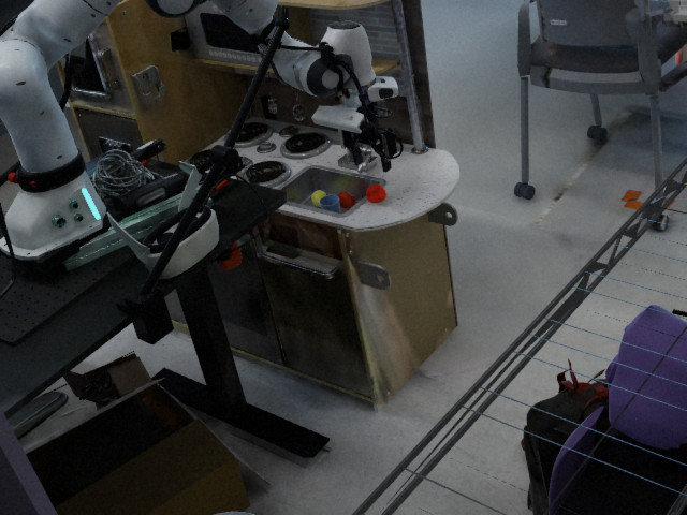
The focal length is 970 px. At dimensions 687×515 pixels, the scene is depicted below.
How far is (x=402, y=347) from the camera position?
8.290 feet

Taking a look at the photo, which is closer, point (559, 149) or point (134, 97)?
point (134, 97)

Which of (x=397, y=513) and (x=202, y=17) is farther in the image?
(x=202, y=17)

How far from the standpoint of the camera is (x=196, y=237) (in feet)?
6.140

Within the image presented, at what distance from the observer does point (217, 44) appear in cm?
249.5

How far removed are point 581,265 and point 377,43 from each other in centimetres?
99.3

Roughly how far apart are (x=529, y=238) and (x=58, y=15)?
1.749 m

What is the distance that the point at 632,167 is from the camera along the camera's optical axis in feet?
10.852

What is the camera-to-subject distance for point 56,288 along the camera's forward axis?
1.894m

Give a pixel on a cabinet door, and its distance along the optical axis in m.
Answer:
[306,323], 2.504 m

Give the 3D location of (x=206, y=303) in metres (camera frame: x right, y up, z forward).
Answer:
(-0.326, -0.109, 2.316)

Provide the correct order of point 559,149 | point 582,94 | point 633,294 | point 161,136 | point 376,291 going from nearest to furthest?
point 376,291 < point 161,136 < point 633,294 < point 559,149 < point 582,94

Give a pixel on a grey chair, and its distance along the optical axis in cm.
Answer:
(622, 43), 268.3 cm

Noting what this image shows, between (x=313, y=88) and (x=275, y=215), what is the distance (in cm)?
41.7

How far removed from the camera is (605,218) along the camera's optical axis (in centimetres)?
307.7

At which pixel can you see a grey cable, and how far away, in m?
[121, 189], 2.143 m

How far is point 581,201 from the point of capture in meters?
3.186

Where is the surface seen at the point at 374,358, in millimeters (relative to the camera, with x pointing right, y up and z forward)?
(76, -253, 2431)

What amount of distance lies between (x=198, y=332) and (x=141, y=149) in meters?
0.465

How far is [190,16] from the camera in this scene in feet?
8.159
